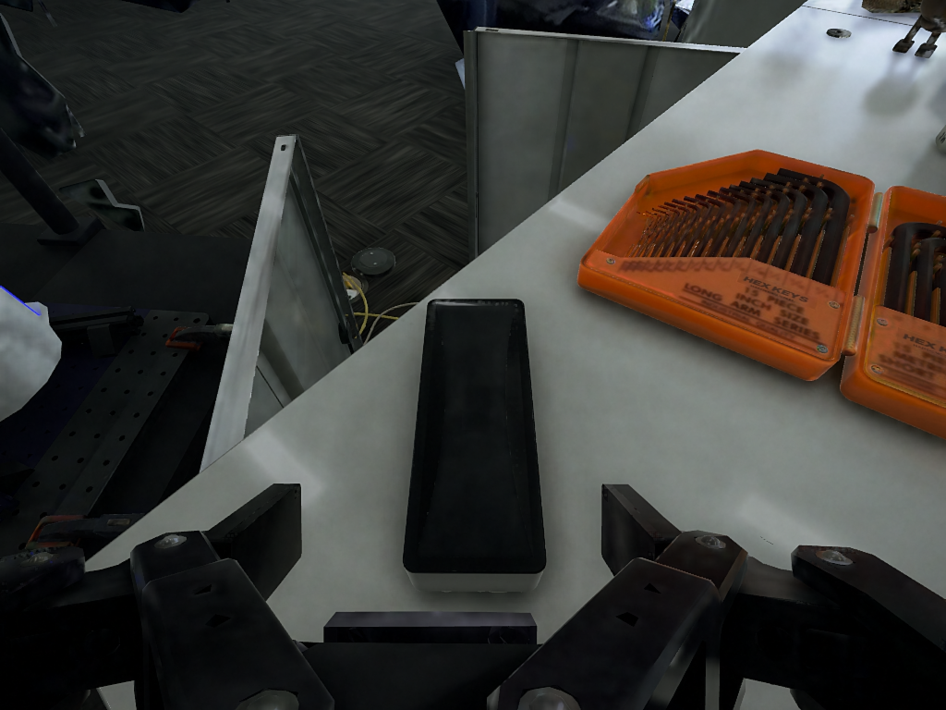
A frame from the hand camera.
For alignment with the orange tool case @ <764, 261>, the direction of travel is right.
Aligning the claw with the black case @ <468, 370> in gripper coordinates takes 4mm right and 38mm up.
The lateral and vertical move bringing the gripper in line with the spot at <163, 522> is 120mm left and 24mm down.
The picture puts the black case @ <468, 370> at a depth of 193mm.
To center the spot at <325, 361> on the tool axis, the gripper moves 161mm left and 27mm up.
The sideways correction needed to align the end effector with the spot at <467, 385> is 4mm right.
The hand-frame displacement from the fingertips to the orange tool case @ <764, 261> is 172mm right, 96mm up and 119mm forward.
